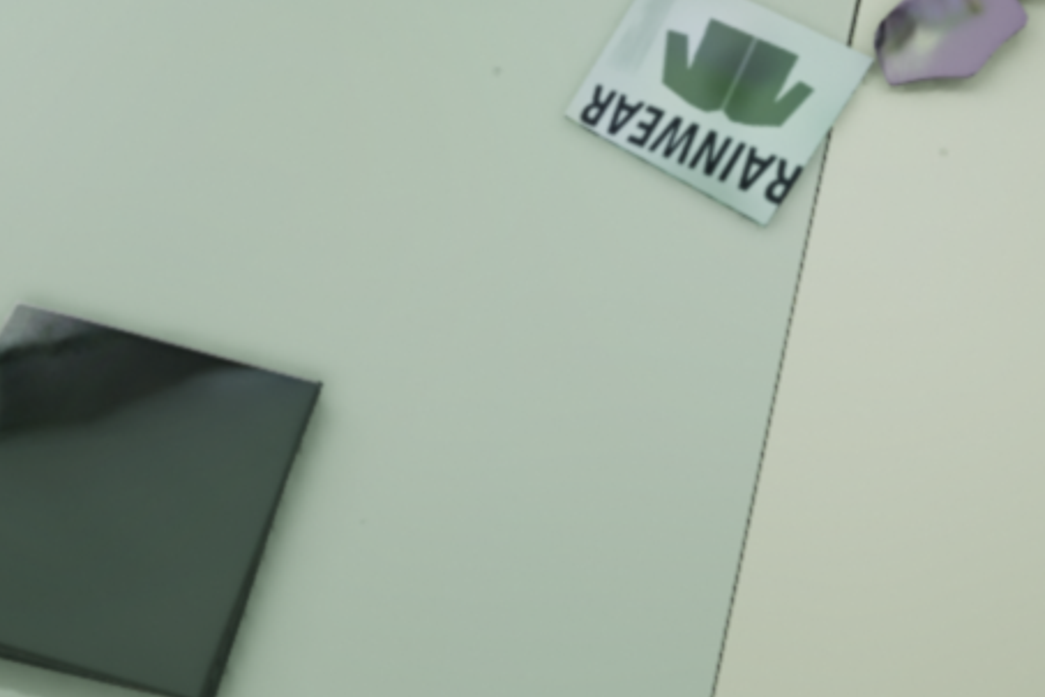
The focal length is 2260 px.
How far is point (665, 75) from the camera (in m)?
2.442
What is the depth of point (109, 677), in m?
2.094
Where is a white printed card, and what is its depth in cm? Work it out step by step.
Pixel: (760, 95)
Edge pixels: (616, 31), (820, 144)
Size in the image = √((820 − 616)² + (144 − 31)²) = 233 px
Actual size ≈ 25.7 cm
Distance = focal length × actual size / size in the image = 2260 × 25.7 / 233 = 249.3 cm
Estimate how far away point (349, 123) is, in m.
2.426
